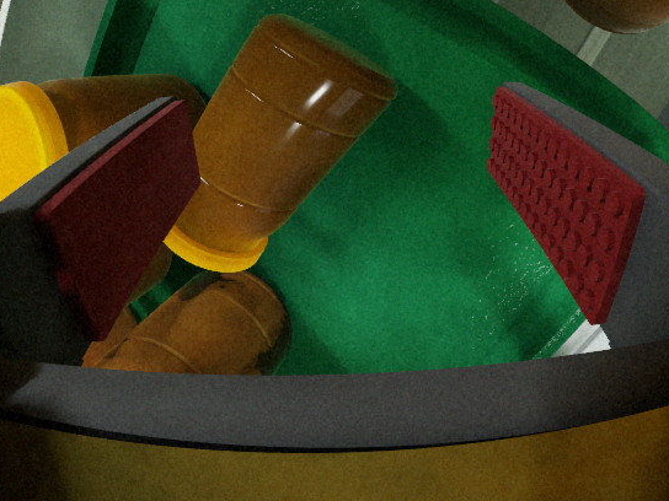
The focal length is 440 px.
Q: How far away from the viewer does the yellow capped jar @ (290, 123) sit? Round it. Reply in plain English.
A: The camera is separated from the yellow capped jar @ (290, 123) by 16 centimetres.
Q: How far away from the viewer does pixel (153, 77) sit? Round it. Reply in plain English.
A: The camera is separated from pixel (153, 77) by 20 centimetres.
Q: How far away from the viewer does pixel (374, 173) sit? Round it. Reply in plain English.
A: The camera is separated from pixel (374, 173) by 21 centimetres.
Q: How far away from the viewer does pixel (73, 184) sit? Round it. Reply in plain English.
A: The camera is separated from pixel (73, 184) by 5 centimetres.
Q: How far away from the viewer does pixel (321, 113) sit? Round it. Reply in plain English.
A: The camera is separated from pixel (321, 113) by 15 centimetres.
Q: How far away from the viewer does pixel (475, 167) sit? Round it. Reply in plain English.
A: The camera is separated from pixel (475, 167) by 20 centimetres.
